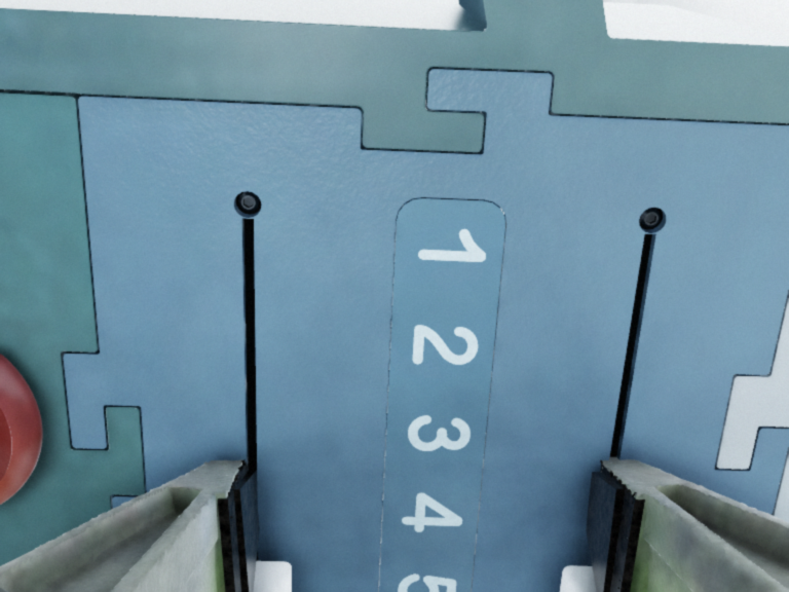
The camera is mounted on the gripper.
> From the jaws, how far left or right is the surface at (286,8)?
Left: 0.8 in.
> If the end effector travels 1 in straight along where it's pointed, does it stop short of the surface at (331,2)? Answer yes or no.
Yes.
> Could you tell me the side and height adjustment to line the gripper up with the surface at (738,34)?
Right: 1.8 in; up: 2.8 in.
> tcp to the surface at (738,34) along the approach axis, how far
0.6 in.
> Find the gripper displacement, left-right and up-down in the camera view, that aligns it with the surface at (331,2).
Left: 0.5 in; up: 2.9 in.
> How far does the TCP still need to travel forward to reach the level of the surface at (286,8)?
0.9 in.
